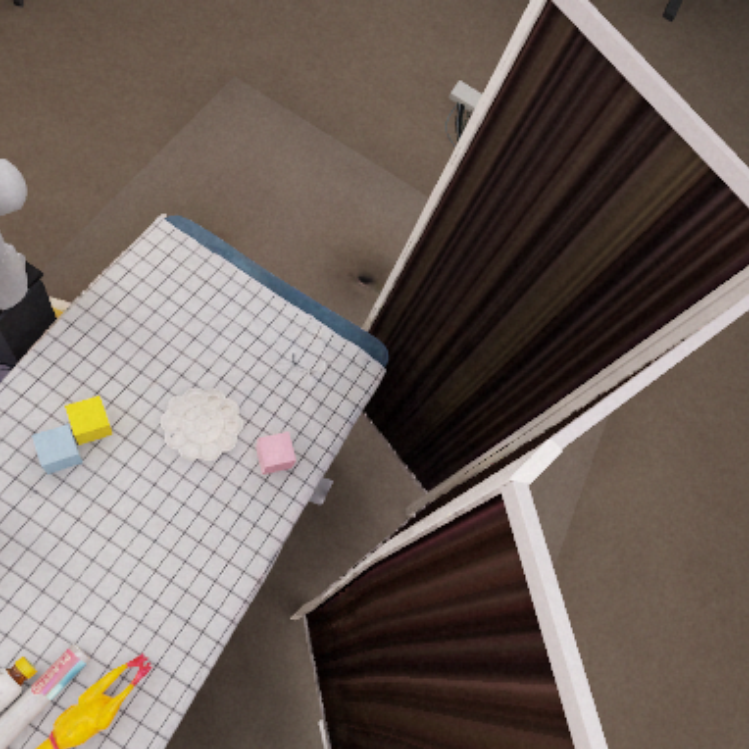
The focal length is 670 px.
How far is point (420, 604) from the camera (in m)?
0.894
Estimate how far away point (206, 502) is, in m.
1.488
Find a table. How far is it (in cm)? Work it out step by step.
Pixel: (277, 285)
Edge pixels: (174, 215), (388, 357)
Apparent size = √((388 − 174)² + (357 − 215)²) = 257 px
True size ≈ 66.2 cm
Distance = focal length × true size ÷ apparent size = 670 × 66.2 ÷ 257 = 172.6 cm
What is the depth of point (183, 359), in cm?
159.7
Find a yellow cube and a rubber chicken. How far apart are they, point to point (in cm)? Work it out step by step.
Yellow cube: pixel (91, 428), depth ≈ 140.9 cm
Rubber chicken: pixel (95, 718), depth ≈ 122.7 cm
Difference in the image plane ≈ 52.6 cm
Depth difference = 140.9 − 122.7 = 18.2 cm
Straight-line distance = √(difference in the image plane² + depth difference²) = √(52.6² + 18.2²) = 55.7 cm
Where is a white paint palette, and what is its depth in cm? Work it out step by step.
Pixel: (206, 428)
Edge pixels: (161, 424), (243, 424)
Apparent size = 243 − 161 = 82 px
True size ≈ 18.0 cm
Distance = focal length × true size ÷ apparent size = 670 × 18.0 ÷ 82 = 147.1 cm
